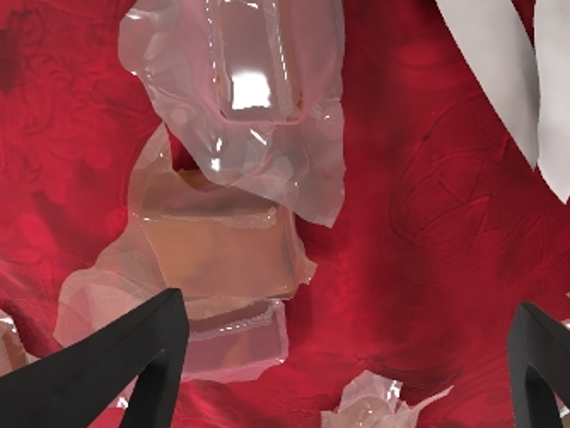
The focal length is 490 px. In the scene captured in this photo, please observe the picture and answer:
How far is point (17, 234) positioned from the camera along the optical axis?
289mm

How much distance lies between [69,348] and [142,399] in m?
0.028

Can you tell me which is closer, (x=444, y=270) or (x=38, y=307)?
(x=444, y=270)

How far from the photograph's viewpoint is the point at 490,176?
10.25 inches

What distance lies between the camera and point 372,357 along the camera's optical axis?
1.103ft

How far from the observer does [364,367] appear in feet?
1.145

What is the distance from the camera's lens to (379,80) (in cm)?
22.4

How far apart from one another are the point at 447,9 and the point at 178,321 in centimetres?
16.0

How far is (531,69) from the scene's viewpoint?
214 millimetres

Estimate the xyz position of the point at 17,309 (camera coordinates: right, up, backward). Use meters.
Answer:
(-0.204, -0.074, -0.333)

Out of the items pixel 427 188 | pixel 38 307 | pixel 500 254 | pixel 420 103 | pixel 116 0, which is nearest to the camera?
pixel 116 0

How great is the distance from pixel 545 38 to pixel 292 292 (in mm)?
177

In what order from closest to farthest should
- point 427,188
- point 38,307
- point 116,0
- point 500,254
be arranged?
1. point 116,0
2. point 427,188
3. point 500,254
4. point 38,307

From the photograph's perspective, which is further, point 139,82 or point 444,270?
point 444,270

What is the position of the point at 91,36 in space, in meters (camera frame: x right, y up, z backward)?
(-0.097, 0.085, -0.218)

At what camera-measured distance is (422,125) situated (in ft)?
0.786

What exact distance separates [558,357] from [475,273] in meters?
0.239

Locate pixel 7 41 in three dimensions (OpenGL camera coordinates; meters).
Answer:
(-0.148, 0.086, -0.219)

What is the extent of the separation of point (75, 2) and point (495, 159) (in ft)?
0.776

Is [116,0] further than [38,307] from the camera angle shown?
No

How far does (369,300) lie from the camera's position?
0.301m

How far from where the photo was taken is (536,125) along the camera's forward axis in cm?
21.7

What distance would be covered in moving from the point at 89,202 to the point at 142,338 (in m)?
0.206
